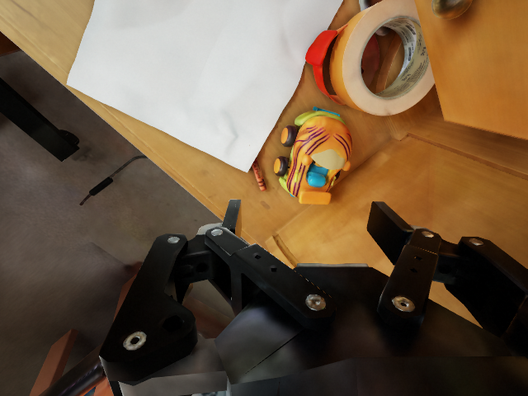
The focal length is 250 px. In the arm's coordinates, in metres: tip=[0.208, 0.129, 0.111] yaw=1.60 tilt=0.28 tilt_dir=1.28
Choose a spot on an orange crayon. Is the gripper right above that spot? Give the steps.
Orange crayon: pixel (259, 180)
Spot straight below the gripper: (245, 135)
Gap right in the image ≈ 0.019 m
Gap up in the image ≈ -0.066 m
Image right, in the arm's axes = (cos(yaw), sin(yaw)) = (cos(1.60), sin(1.60)) = (-0.029, 1.000)
Image up, in the arm's axes = (-sin(yaw), cos(yaw)) = (-1.000, -0.029)
Move = gap right × image right + gap up × image up = 0.019 × (-0.029, 1.000) + (-0.066) × (-1.000, -0.029) = (0.065, 0.021) m
Target = tip + move = (0.208, 0.129) + (0.065, 0.021) = (0.273, 0.150) m
Length of the move = √(0.065² + 0.021²) = 0.068 m
Lined up (within 0.02 m)? 0.068 ≥ 0.02, so no
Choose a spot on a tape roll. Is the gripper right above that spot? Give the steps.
Tape roll: pixel (357, 94)
Spot straight below the gripper: (245, 135)
Gap right in the image ≈ 0.123 m
Gap up in the image ≈ 0.054 m
Image right, in the arm's axes = (cos(yaw), sin(yaw)) = (cos(1.60), sin(1.60)) = (-0.029, 1.000)
Image up, in the arm's axes = (-sin(yaw), cos(yaw)) = (-1.000, -0.029)
Move = gap right × image right + gap up × image up = 0.123 × (-0.029, 1.000) + 0.054 × (-1.000, -0.029) = (-0.058, 0.121) m
Target = tip + move = (0.208, 0.129) + (-0.058, 0.121) = (0.150, 0.250) m
Length of the move = √((-0.058)² + 0.121²) = 0.134 m
Lined up (within 0.02 m)? 0.134 ≥ 0.02, so no
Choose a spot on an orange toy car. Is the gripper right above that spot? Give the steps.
Orange toy car: pixel (327, 144)
Spot straight below the gripper: (245, 135)
Gap right in the image ≈ 0.092 m
Gap up in the image ≈ -0.003 m
Image right, in the arm's axes = (cos(yaw), sin(yaw)) = (cos(1.60), sin(1.60)) = (-0.029, 1.000)
Image up, in the arm's axes = (-sin(yaw), cos(yaw)) = (-1.000, -0.029)
Move = gap right × image right + gap up × image up = 0.092 × (-0.029, 1.000) + (-0.003) × (-1.000, -0.029) = (0.000, 0.092) m
Target = tip + move = (0.208, 0.129) + (0.000, 0.092) = (0.208, 0.221) m
Length of the move = √(0.000² + 0.092²) = 0.092 m
Lined up (within 0.02 m)? 0.092 ≥ 0.02, so no
